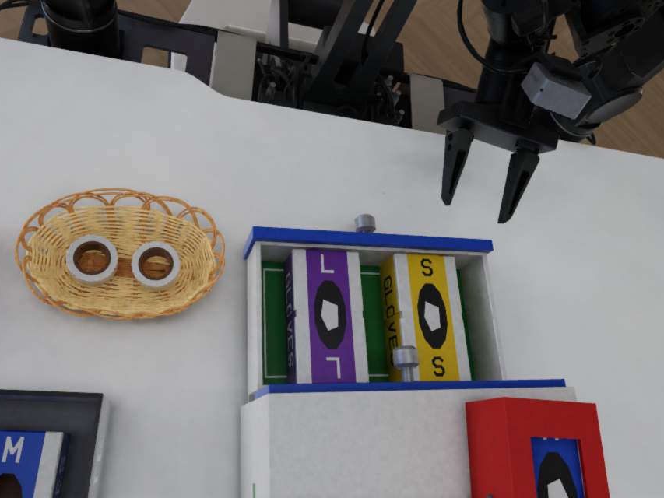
How far into the scene is the holder at column 505, row 422, counting from the camera? -> 36.8 cm
How far is the purple box at column 326, row 280 from me, looking through this camera? -> 51.0 cm
How far is the yellow wicker basket at column 96, row 303 from me, looking through this camera? -> 47.3 cm
Could you estimate how far the tape roll at column 82, row 243 is from the camera? -> 47.1 cm
Is pixel column 100, row 179 nearer the camera than the cabinet at column 359, row 436, or is it the reverse? -> The cabinet at column 359, row 436
Please report the distance between the lens and pixel column 26, row 205. -> 51.1 cm
